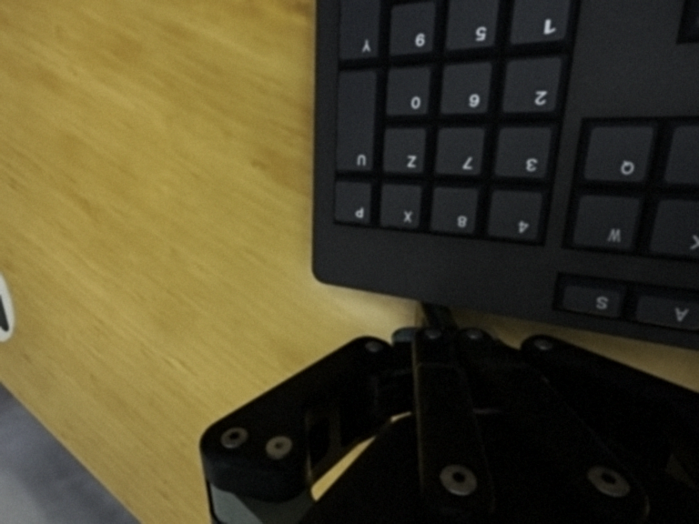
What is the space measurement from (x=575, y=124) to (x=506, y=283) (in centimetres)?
5.2

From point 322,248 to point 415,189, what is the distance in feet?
0.153

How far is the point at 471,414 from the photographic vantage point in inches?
3.28

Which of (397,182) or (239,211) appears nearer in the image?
(397,182)

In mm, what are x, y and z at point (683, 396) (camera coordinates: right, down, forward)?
(78, 31, 94)

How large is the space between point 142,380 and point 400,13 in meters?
0.277

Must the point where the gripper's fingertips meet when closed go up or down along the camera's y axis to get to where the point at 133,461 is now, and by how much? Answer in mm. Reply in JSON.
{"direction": "down", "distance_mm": 137}

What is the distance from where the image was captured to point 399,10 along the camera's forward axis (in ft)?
0.426

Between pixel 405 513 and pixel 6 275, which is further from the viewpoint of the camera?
pixel 6 275

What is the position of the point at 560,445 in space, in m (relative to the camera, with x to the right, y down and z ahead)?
(0.039, 0.034, 0.075)

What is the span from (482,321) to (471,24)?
10.6cm

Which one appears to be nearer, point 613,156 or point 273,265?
point 613,156

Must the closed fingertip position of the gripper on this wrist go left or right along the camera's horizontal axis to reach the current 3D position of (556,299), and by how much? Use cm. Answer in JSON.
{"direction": "right", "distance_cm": 3.4}

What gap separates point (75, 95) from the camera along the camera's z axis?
0.241 meters

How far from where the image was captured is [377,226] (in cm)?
15.1

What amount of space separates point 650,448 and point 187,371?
0.238 meters

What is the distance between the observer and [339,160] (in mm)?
149

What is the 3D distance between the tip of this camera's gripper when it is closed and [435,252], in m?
0.035

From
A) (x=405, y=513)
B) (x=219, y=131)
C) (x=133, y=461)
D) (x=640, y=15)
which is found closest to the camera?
(x=405, y=513)

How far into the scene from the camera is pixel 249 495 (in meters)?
0.079

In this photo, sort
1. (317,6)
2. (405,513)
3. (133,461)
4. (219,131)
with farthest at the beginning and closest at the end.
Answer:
(133,461) > (219,131) > (317,6) > (405,513)

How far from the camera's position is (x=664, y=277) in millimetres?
115

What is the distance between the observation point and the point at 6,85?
0.269 metres

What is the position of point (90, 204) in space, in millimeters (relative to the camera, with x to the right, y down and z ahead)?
(-167, -37, 260)

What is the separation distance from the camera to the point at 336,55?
0.146 m

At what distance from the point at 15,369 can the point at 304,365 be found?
0.330 m

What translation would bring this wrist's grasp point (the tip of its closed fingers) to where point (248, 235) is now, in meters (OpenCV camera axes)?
(-0.085, -0.034, 0.038)
